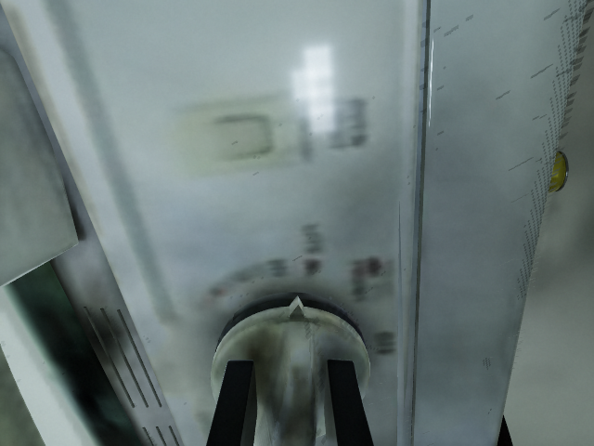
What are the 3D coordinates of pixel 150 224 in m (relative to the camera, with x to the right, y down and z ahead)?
(-0.040, 0.000, 0.087)

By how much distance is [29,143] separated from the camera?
8.1 cm

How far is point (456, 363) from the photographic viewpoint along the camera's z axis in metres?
0.108

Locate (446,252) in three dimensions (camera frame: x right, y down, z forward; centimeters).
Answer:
(4.3, 0.8, 9.1)

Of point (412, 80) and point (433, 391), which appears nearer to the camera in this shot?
point (412, 80)

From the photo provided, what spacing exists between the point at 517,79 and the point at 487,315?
0.225ft

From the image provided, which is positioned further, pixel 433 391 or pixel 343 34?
pixel 433 391

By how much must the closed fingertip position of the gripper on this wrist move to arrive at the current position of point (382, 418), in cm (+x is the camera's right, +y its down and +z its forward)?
(3.4, 3.0, 3.2)

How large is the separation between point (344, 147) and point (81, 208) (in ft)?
0.263

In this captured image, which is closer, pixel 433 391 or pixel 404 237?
pixel 404 237

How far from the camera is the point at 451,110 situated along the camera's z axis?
75mm

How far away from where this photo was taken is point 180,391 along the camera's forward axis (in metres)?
0.113

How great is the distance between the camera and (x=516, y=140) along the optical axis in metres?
0.078

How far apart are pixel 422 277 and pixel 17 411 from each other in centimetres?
11.7

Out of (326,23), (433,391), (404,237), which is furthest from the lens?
(433,391)

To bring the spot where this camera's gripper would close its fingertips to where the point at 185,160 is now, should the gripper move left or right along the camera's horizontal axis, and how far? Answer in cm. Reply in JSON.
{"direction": "left", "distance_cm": 2.7}

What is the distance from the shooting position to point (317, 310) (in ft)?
0.287

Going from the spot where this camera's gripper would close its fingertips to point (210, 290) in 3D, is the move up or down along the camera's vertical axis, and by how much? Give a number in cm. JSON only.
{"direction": "up", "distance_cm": 2.4}

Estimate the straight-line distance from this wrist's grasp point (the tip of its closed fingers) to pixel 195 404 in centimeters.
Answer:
5.1

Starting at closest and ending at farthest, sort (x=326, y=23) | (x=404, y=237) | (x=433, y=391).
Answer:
(x=326, y=23) < (x=404, y=237) < (x=433, y=391)

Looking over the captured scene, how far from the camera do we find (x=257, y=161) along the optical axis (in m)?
0.080

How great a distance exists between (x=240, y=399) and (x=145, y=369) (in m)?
0.069

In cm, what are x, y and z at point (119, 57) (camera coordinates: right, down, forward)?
(-4.0, -3.7, 7.1)

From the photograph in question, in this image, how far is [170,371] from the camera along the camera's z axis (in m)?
0.109

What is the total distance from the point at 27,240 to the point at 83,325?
44mm

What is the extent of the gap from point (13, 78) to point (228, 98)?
0.181ft

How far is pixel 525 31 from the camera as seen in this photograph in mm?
69
